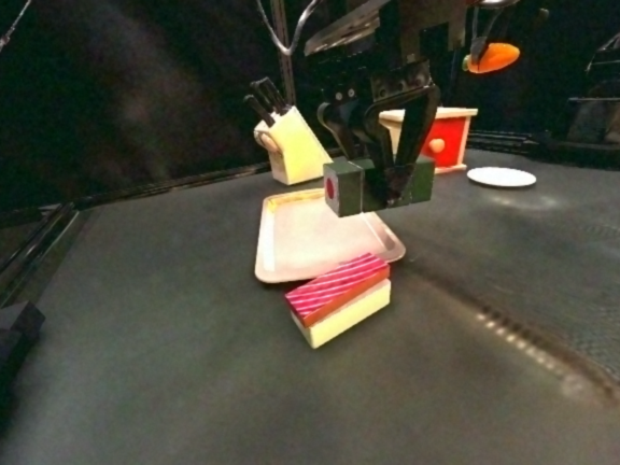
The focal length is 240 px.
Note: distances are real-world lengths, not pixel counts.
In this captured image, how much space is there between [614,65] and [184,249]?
0.767m

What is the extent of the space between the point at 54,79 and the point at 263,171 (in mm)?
335

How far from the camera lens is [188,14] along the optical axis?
43.9 centimetres

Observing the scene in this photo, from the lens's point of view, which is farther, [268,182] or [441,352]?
[268,182]

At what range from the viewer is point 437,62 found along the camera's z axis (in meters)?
0.720

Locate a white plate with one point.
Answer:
(494, 179)

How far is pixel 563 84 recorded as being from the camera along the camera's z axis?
0.550m

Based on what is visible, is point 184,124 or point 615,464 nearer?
point 615,464

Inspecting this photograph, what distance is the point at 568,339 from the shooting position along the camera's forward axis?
135 mm

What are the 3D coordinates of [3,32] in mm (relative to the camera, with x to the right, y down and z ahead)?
(-404, -268, 371)

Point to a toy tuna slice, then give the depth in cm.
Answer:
(354, 277), 16.6 cm

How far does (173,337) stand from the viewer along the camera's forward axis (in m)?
0.186

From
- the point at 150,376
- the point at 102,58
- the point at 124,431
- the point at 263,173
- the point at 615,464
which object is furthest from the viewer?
the point at 263,173

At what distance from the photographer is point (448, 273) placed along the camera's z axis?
7.95 inches

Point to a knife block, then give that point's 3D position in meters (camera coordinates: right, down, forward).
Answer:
[308, 164], at (0.003, -0.130, 0.461)

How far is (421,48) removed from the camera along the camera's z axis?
0.115 metres

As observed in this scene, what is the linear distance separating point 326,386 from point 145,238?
12.10 inches

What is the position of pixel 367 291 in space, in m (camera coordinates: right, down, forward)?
(0.044, 0.043, 0.169)

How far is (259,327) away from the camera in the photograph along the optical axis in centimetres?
18.2

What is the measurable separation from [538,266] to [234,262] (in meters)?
0.294
